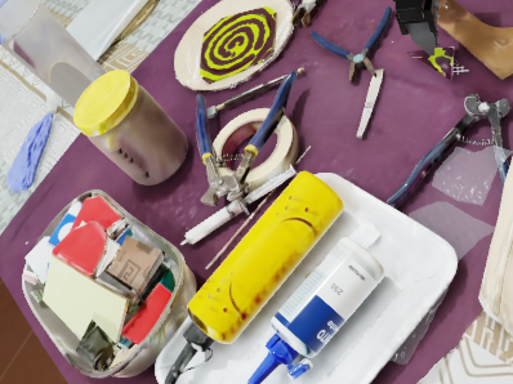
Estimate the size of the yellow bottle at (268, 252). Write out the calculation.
Real size: about 18.3 cm
Endpoints: (203, 331), (326, 184)
Size in pixels = sqrt((326 - 203)^2 + (331 - 184)^2) = 192 px
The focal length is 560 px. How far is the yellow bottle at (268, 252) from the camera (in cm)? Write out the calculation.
Depth = focal length * real size / size in pixels = 560 * 18.3 / 192 = 53.4 cm
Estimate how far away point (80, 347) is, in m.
0.583
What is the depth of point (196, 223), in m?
0.659
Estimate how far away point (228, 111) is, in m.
0.731
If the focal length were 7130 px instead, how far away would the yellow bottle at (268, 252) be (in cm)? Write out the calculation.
Depth = focal length * real size / size in pixels = 7130 * 18.3 / 192 = 679.6 cm
